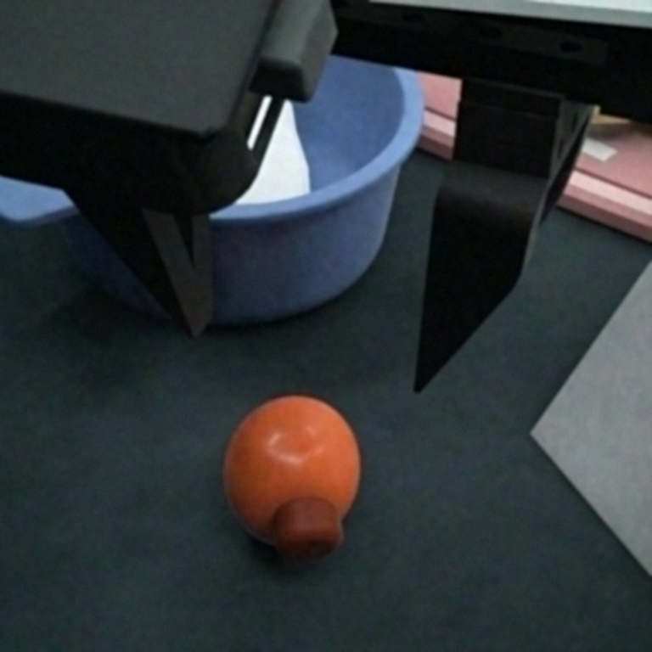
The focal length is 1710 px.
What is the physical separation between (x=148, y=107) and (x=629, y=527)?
230mm

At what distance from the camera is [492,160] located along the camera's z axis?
0.321m

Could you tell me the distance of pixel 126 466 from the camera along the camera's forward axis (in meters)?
0.438

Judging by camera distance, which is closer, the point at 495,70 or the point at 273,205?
the point at 495,70

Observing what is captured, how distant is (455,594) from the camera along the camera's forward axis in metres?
0.405

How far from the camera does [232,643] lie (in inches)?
15.50

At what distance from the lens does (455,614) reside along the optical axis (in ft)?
1.315

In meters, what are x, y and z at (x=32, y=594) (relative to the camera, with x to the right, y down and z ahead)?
(-0.069, 0.064, 0.405)

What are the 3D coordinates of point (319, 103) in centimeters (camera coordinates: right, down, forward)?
(-0.2, -6.9, 52.9)

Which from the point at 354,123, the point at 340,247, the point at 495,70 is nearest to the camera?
the point at 495,70

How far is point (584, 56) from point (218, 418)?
0.582 feet

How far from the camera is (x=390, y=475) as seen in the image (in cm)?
43.6

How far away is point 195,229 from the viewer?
1.259ft

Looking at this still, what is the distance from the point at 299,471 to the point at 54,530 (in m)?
0.068

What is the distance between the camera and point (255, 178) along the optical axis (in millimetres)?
248

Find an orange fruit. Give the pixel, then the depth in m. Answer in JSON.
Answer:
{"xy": [275, 473], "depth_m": 0.394}

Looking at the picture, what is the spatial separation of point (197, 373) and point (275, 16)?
242mm

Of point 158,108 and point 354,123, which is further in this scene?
point 354,123
